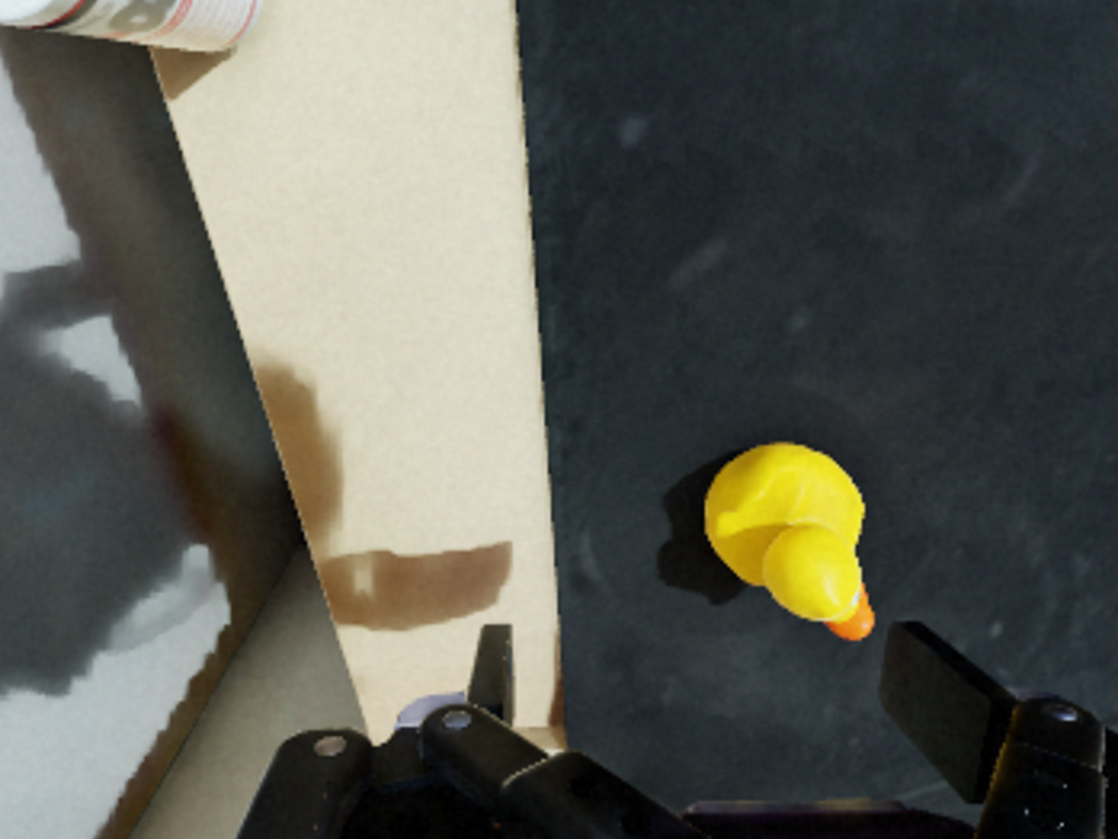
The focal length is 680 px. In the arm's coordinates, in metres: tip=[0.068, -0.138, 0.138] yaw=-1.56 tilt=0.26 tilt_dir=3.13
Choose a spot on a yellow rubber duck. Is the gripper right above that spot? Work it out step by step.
Yellow rubber duck: at (764, 533)
Where the gripper would land: (635, 417)
Gap right in the image ≈ 0.053 m
Gap up in the image ≈ -0.038 m
Image right, in the arm's axes = (cos(yaw), sin(yaw)) = (cos(-1.56), sin(-1.56)) = (0.011, -1.000)
Image up, in the arm's axes = (-sin(yaw), cos(yaw)) = (1.000, 0.011)
Move = gap right × image right + gap up × image up = 0.053 × (0.011, -1.000) + (-0.038) × (1.000, 0.011) = (-0.037, -0.053) m
New position = tip + move = (0.068, -0.138) + (-0.037, -0.053) = (0.031, -0.191) m
Distance to move = √((-0.037)² + (-0.053)²) = 0.065 m
Lined up (within 0.02 m)? 0.065 ≥ 0.02, so no
